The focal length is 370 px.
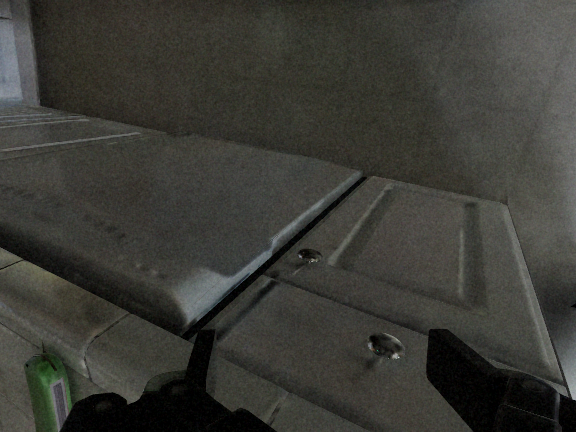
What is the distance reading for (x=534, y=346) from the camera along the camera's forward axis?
1.271 ft

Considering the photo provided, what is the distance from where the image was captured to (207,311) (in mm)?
379

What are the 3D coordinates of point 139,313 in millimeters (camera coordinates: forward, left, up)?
(352, 146, -96)

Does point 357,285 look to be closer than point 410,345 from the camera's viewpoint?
No

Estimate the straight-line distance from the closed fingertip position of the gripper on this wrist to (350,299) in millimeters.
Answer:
265

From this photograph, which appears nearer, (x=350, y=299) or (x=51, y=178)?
(x=350, y=299)

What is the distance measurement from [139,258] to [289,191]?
1.172ft

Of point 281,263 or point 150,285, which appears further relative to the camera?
point 281,263

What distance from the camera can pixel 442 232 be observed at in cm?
64.8

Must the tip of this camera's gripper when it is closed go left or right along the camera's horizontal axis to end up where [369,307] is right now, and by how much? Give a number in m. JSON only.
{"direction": "right", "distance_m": 0.075}

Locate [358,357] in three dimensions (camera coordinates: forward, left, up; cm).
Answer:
(32.9, -6.0, -12.2)

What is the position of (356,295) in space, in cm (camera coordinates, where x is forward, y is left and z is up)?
(42.6, -7.5, -8.9)

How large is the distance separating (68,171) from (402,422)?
0.661m

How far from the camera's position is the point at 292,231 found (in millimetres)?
572

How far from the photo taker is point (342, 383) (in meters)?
0.298

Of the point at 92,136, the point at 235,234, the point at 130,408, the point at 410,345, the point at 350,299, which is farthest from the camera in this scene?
the point at 92,136

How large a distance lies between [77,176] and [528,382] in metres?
0.698

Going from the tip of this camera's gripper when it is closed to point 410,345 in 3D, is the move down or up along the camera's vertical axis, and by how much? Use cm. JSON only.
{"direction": "down", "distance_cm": 6.6}

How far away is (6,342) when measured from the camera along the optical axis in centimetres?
34.9

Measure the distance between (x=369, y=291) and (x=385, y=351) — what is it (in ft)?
0.380

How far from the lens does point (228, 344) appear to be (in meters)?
0.316

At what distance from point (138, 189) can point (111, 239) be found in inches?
7.55

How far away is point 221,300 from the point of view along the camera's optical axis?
40.1 centimetres

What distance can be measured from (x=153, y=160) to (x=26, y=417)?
0.540 m

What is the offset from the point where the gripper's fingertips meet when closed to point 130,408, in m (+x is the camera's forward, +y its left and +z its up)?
(-0.066, 0.056, 0.000)

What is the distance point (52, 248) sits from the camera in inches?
16.24

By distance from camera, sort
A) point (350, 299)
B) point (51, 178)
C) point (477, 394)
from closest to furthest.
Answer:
point (477, 394) → point (350, 299) → point (51, 178)
